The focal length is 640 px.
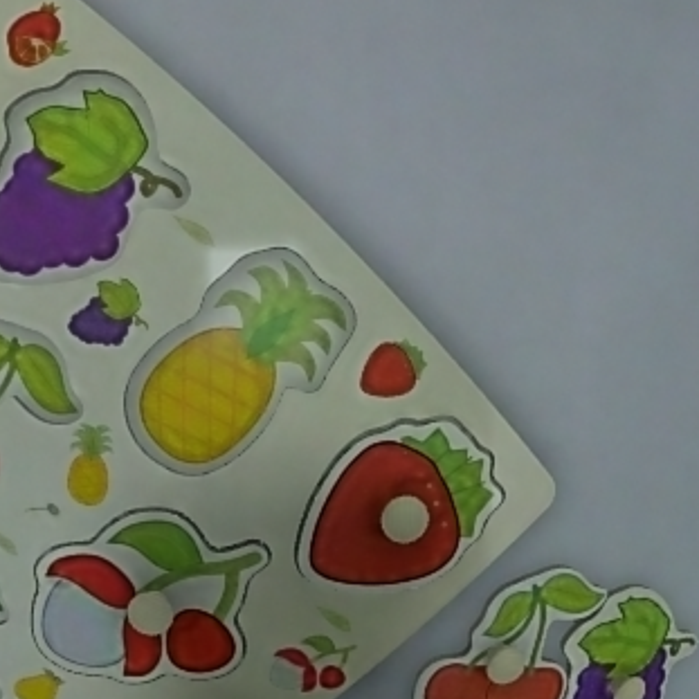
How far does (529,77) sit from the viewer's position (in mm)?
191

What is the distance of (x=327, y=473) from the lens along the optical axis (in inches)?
7.02

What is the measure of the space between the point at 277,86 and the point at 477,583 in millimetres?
162

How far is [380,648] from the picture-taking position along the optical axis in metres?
0.177

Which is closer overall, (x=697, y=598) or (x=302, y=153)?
(x=302, y=153)

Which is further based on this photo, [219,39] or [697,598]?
[697,598]

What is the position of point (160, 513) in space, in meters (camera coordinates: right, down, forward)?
(-0.052, 0.045, 0.168)

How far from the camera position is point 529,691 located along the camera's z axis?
190 mm

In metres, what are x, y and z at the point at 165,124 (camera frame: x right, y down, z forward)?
(-0.049, -0.064, 0.168)

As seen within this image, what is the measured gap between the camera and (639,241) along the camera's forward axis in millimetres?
197

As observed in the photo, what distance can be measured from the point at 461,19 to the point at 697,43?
3.79 inches

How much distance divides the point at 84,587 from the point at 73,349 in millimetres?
70

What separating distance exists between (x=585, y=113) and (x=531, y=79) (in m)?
0.021

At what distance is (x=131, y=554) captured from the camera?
167 millimetres

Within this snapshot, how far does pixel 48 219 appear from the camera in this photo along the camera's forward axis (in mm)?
167

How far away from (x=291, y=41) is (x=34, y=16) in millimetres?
78

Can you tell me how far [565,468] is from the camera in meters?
0.194

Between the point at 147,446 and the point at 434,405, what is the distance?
0.267 feet

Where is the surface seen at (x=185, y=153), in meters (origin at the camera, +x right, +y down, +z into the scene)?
(-0.044, -0.055, 0.169)

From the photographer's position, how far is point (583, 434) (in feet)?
0.639

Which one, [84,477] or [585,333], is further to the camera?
[585,333]
